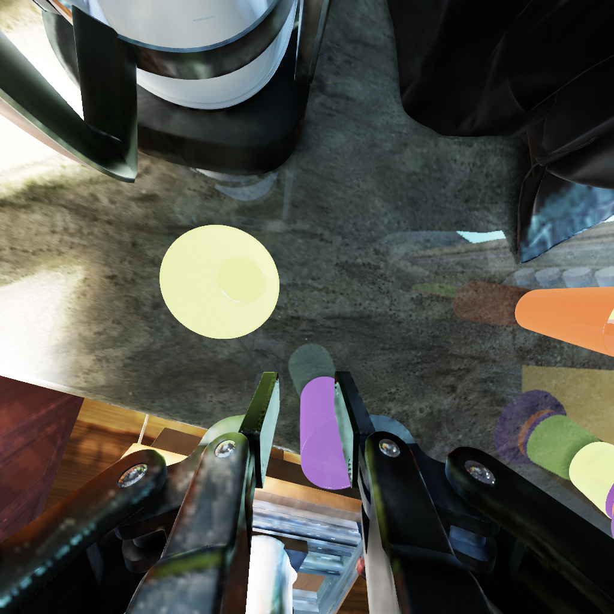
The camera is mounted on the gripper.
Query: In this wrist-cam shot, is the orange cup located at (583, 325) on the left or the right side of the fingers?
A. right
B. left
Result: A
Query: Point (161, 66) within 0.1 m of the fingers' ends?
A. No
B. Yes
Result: A
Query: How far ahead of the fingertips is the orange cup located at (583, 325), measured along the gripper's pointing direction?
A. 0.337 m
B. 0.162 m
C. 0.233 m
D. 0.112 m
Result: D
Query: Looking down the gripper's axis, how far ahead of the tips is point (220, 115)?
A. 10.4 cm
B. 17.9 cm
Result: A
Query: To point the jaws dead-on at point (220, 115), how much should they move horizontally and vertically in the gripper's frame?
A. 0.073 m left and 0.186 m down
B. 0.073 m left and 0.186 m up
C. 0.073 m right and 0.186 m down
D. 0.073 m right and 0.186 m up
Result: B
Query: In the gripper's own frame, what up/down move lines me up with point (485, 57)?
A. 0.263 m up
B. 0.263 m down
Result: A
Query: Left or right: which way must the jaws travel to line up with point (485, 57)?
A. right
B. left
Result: A
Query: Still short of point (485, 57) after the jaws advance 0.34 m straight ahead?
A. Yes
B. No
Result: B
